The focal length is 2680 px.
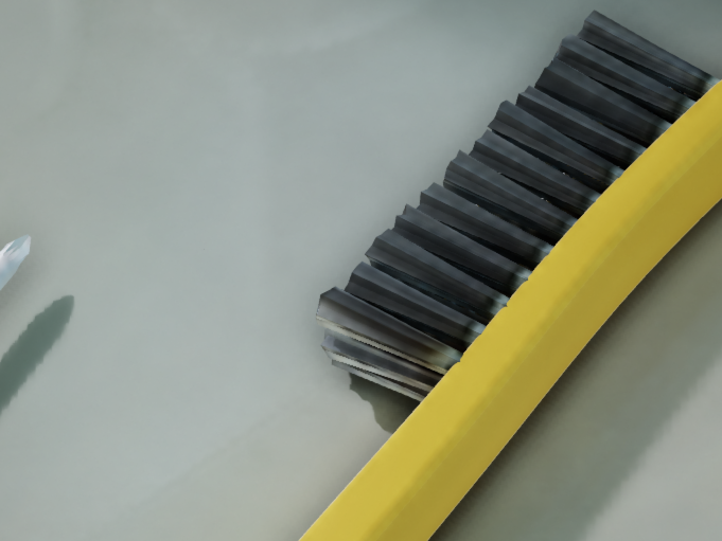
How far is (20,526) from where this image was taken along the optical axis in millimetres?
380

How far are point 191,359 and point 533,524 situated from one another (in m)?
0.06

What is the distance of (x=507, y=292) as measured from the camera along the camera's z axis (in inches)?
14.84

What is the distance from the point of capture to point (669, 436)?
1.228 ft

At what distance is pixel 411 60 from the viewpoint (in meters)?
0.43

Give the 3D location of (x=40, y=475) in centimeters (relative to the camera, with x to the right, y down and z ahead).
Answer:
(-4.6, 3.0, 38.6)

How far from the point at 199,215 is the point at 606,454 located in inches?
3.09

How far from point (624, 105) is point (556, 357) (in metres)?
0.04

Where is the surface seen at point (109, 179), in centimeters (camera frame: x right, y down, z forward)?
(-3.9, -1.4, 42.0)

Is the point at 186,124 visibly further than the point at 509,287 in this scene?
Yes

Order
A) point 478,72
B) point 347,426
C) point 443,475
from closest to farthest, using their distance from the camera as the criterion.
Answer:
point 443,475, point 347,426, point 478,72

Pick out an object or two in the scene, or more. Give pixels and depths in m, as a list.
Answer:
- small yellow screwdriver [3,266]: 0.398 m
- yellow brush [487,274]: 0.377 m

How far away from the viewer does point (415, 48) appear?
0.43m

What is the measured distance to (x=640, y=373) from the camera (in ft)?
1.25

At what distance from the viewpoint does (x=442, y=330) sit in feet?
1.22

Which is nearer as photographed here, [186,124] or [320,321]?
[320,321]

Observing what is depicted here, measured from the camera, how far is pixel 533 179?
15.22 inches

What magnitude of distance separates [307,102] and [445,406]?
79 millimetres
